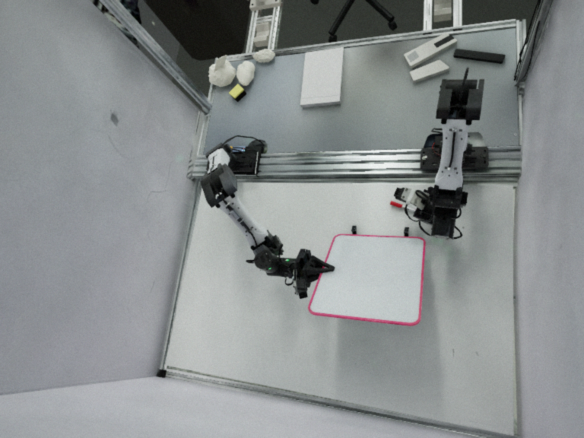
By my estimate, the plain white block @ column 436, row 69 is 1.38m from the camera.
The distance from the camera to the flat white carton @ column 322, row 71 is 1.52m.
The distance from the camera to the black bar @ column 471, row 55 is 1.35m.
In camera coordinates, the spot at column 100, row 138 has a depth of 1.18m.
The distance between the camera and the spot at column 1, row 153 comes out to 0.91m.
